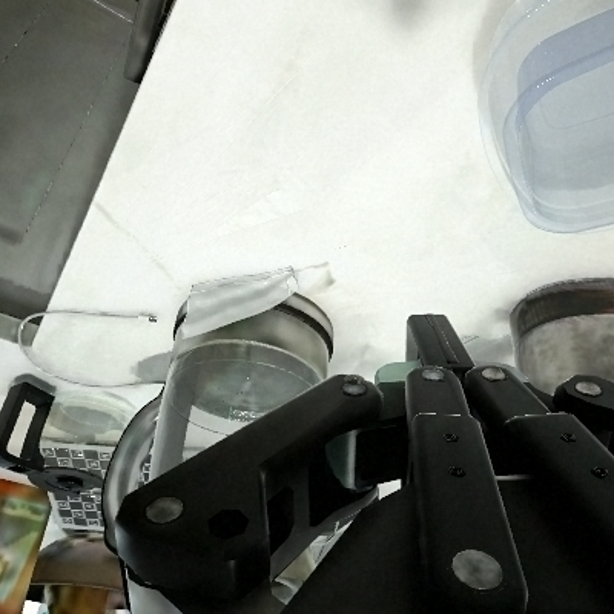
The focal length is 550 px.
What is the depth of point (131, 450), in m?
0.51
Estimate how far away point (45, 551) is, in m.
1.09
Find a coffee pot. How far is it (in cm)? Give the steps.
Location: (60, 433)
Edge pixels: (36, 486), (77, 390)
Size in the image = √((77 − 36)² + (486 − 390)²) = 104 px
True size ≈ 12.2 cm
Distance = focal length × true size / size in the image = 550 × 12.2 / 104 = 64.5 cm
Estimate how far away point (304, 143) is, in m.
0.38
